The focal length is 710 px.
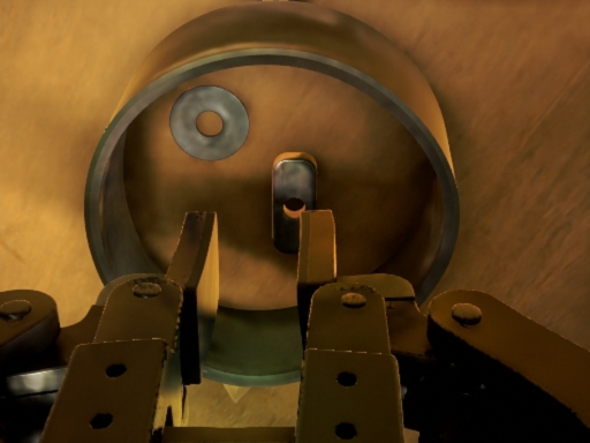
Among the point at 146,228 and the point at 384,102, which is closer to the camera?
the point at 384,102

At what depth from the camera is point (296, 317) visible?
0.190m

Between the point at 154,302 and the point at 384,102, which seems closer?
the point at 154,302

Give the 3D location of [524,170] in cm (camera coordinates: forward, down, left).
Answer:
(17.8, -1.3, -5.8)

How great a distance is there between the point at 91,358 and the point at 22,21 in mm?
103

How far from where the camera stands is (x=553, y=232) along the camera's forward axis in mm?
186

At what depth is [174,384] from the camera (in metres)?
0.099

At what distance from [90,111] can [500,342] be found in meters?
0.114

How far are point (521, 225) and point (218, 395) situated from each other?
10.0cm

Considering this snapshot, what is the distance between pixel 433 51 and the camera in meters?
0.165

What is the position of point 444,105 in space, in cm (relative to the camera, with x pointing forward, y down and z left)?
(17.1, -2.8, -3.6)

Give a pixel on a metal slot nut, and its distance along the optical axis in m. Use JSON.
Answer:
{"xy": [293, 167], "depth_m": 0.172}

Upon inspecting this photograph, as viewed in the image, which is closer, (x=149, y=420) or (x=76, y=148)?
(x=149, y=420)

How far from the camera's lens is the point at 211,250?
145mm

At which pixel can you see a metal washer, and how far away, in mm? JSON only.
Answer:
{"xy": [207, 94], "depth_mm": 167}

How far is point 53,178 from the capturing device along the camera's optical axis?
0.180 m

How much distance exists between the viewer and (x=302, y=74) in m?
0.167

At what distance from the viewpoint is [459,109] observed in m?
0.171

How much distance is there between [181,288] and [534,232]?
10.6 centimetres
